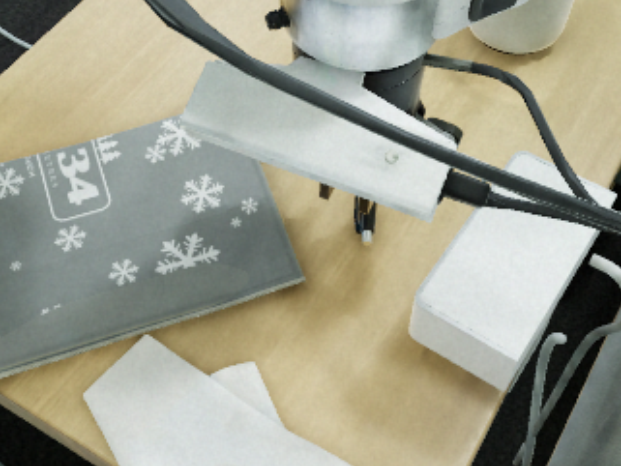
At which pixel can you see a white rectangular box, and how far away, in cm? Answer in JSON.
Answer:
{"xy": [500, 254], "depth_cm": 51.9}

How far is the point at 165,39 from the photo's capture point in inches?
29.05

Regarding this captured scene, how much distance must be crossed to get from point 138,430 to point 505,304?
0.770 feet

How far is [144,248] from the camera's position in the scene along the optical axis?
2.006ft

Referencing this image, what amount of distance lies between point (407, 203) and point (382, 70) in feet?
0.272

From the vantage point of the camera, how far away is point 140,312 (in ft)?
1.919

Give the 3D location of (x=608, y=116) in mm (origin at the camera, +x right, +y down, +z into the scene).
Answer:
(238, -93, 686)

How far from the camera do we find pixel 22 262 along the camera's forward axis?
23.80 inches

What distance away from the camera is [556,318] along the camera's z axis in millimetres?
1452

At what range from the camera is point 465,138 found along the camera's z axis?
67.4 cm

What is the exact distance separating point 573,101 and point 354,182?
0.356 metres

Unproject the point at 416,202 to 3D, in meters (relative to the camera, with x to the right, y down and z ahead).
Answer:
(0.049, -0.015, 0.400)

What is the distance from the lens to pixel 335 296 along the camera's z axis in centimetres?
59.5

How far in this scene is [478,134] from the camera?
676mm

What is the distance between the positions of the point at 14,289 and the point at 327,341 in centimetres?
21.9
